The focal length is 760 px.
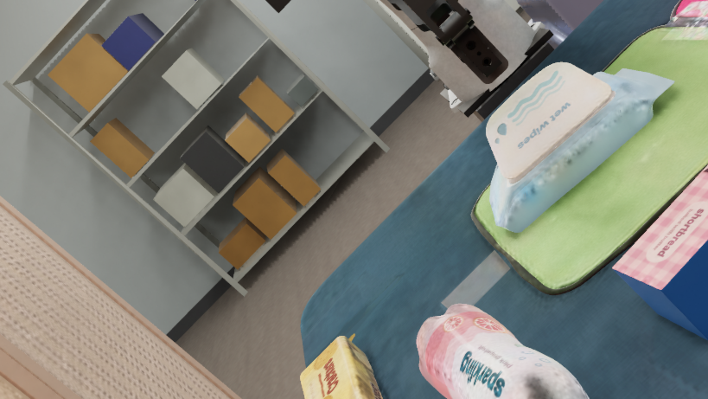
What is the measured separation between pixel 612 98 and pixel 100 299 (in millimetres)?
983

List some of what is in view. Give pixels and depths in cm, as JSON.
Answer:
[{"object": "light blue wipes pack", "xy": [538, 131], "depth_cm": 72.0}]

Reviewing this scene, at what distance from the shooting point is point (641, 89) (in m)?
0.69

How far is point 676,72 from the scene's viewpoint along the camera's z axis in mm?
712

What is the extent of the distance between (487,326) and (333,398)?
0.20 meters

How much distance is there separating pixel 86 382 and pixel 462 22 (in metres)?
0.79

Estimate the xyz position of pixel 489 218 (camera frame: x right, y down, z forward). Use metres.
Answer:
(0.141, 0.020, 0.793)

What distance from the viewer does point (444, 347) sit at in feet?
1.74

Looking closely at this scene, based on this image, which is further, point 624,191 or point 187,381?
point 187,381

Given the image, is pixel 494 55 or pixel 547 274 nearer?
pixel 494 55

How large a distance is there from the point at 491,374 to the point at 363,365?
0.28m

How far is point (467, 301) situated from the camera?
705mm

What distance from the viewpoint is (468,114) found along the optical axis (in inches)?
44.26

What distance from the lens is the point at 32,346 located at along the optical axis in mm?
997

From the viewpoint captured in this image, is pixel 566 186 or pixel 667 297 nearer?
pixel 667 297

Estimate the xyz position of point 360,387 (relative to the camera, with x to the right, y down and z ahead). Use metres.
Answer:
(0.006, 0.161, 0.656)

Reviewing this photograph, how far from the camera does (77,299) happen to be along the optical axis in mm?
1256

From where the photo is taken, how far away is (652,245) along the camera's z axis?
18.47 inches
